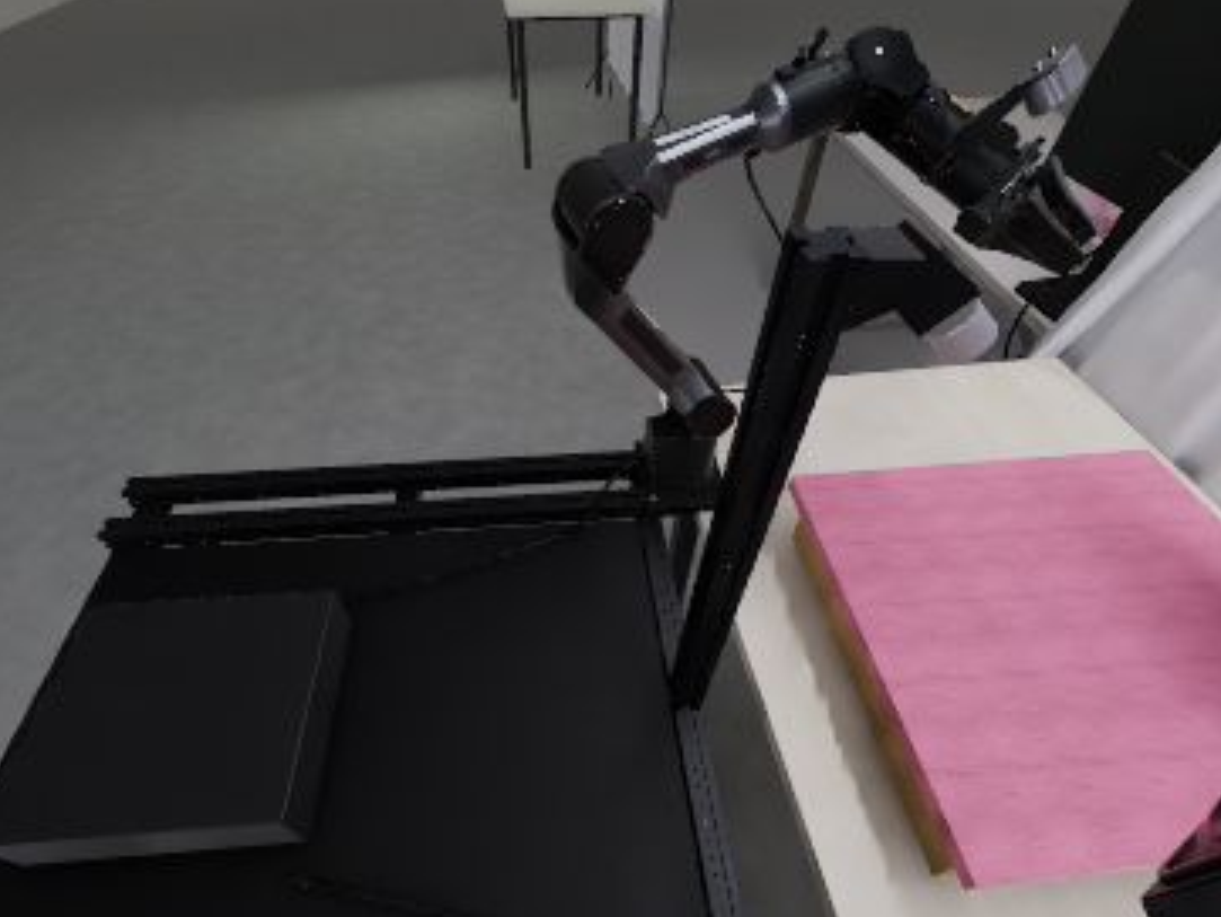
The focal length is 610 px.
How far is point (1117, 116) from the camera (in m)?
1.090
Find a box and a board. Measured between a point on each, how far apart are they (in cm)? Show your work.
Box: pixel (153, 735), depth ≈ 57.2 cm
Board: pixel (962, 607), depth ≈ 62.9 cm
Gap across the image ≈ 79.8 cm
Depth gap = 62.9 - 57.2 = 5.7 cm
Straight-line distance = √(gap across the image² + depth gap²) = √(79.8² + 5.7²) = 80.0 cm
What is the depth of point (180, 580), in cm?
76.8
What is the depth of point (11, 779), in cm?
54.6
